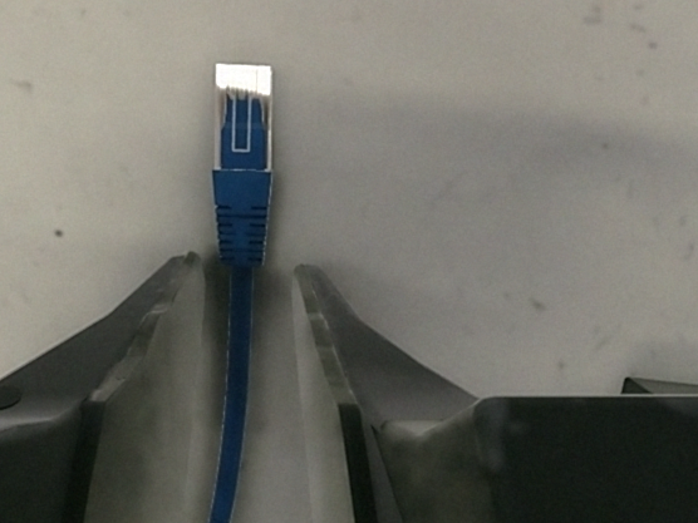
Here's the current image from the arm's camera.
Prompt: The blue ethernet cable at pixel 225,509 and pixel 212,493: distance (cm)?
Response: 0.9

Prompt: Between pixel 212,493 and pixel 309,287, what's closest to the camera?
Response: pixel 309,287

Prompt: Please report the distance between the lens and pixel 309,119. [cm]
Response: 15.9

